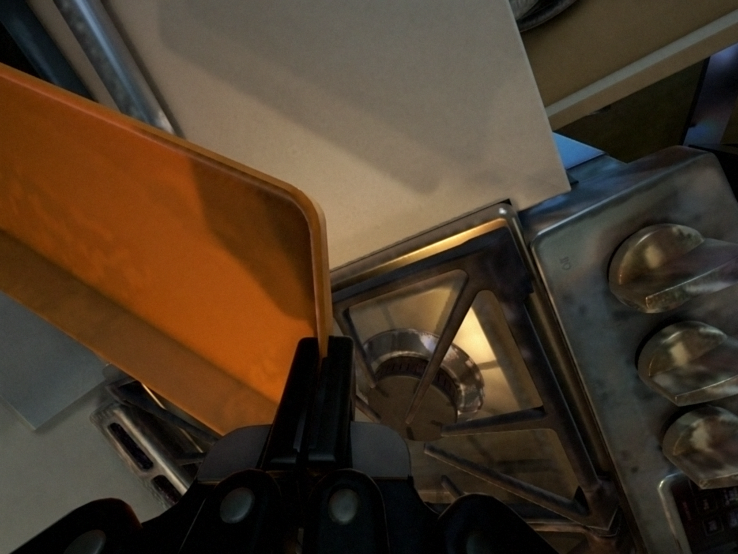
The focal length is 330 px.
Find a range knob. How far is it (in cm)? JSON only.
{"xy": [699, 375], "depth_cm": 18.8}
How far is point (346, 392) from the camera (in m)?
0.070
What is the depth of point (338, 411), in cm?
6.6
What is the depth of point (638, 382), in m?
0.223
